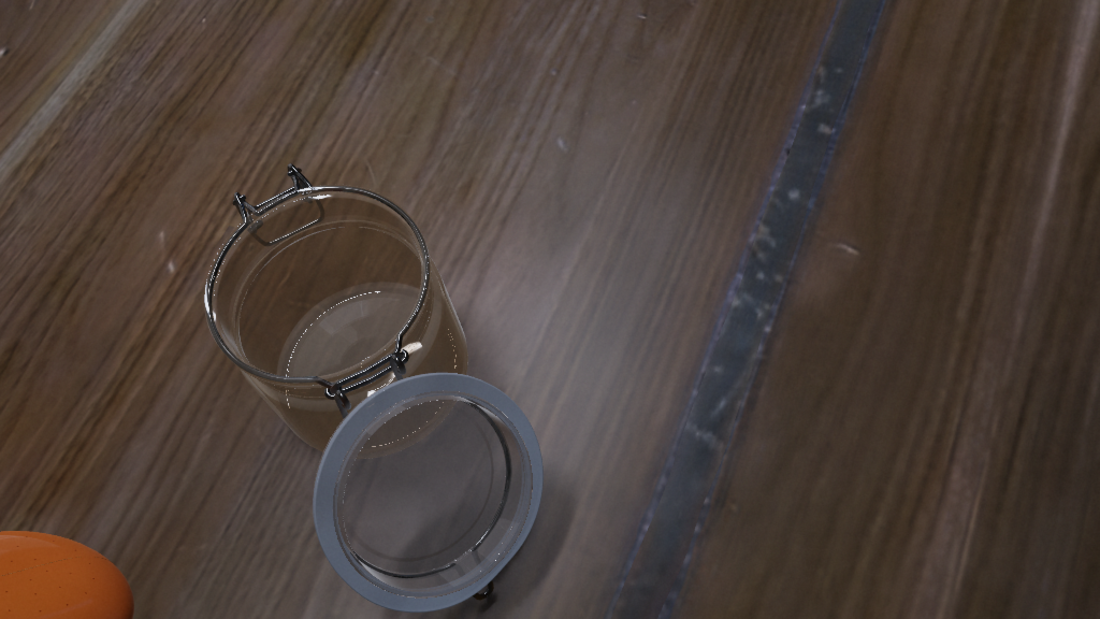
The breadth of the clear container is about 0.074m.
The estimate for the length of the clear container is 0.160m.
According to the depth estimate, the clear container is 0.427m from the camera.
